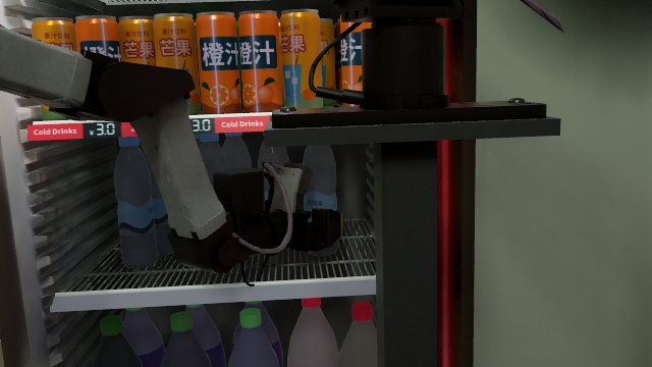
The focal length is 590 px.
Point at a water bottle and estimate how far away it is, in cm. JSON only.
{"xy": [130, 166], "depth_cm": 91.1}
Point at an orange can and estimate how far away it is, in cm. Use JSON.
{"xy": [259, 41], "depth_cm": 78.6}
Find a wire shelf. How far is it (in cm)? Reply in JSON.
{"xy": [138, 272], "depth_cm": 92.7}
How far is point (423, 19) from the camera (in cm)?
41.8
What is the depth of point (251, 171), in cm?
81.0
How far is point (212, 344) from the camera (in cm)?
98.6
